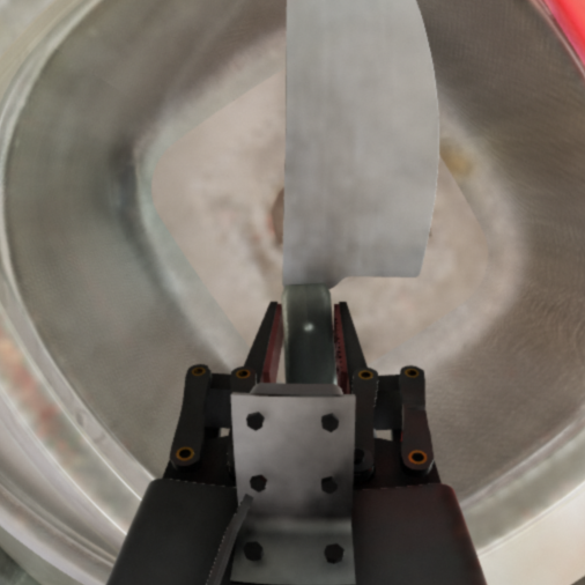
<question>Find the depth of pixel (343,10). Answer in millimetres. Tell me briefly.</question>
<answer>Around 135 mm.</answer>
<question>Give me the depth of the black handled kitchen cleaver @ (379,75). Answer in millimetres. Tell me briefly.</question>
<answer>Somewhere near 150 mm.</answer>
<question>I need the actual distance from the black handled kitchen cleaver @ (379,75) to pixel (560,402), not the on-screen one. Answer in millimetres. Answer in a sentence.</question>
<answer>The distance is about 218 mm.</answer>
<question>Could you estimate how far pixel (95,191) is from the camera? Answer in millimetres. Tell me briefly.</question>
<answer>Approximately 261 mm.</answer>
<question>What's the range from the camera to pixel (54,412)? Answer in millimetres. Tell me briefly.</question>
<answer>168 mm, roughly.</answer>
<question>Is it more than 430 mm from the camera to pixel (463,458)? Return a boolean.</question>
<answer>false</answer>
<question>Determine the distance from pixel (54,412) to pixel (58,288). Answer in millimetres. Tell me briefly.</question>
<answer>Close to 76 mm.</answer>
